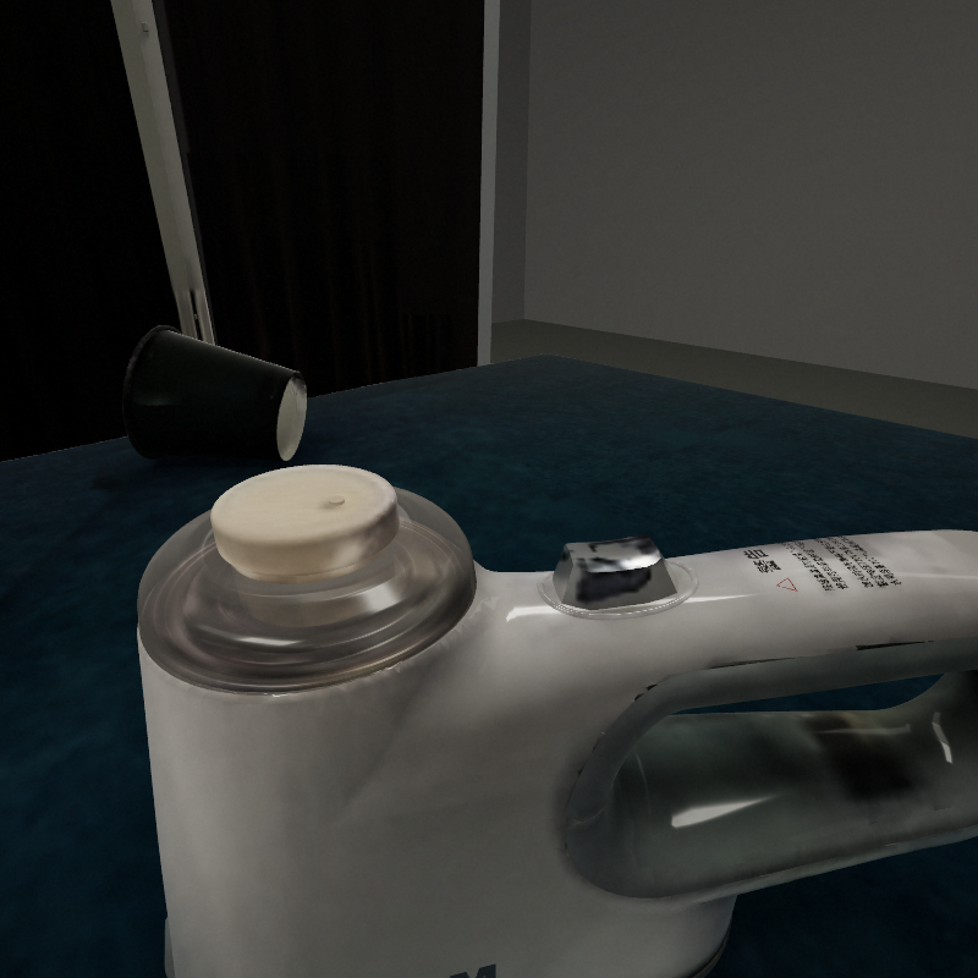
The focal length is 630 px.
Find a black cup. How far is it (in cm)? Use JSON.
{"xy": [176, 390], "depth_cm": 39.2}
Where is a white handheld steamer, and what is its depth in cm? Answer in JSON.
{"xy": [352, 737], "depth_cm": 9.5}
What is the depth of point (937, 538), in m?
0.133
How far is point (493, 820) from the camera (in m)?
0.108
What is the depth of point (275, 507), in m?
0.106
